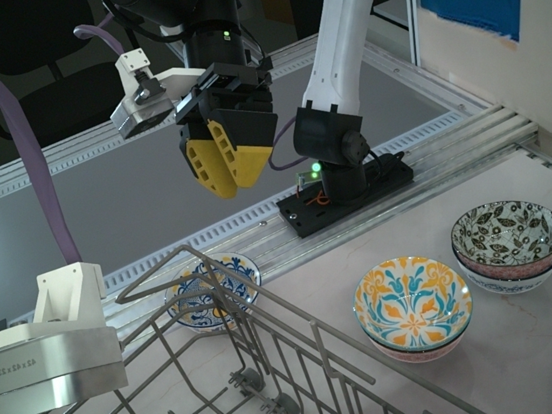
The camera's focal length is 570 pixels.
How far apart, point to point, are the grey wire dish rack @ <255, 384> and point <231, 128> in inches? Tell me briefly.
Somewhere around 11.4 inches.
What's the depth to the grey wire dish rack @ <255, 384> in inches? Tell me briefly.
24.2 inches, roughly.
Is point <29, 106> or is point <467, 60> the farther one from the camera? Answer in a sentence.
The more distant is point <29, 106>.
What is the depth value of point <521, 125> in inches? Answer in a sentence.
It's roughly 35.7 inches from the lens.
From where this photo was taken, how far away is point <214, 142> in inches? Answer in a sentence.
I'd estimate 21.0 inches.
Who is nearer to the camera, point <36, 372> or point <463, 307>? Tell me briefly.
Closer: point <36, 372>
Depth reading at point <231, 128> in inches? Tell me briefly.
Approximately 18.8 inches.
How far is point <467, 60> from point <29, 106> in inches? Tell me briefly.
Close to 69.1 inches.
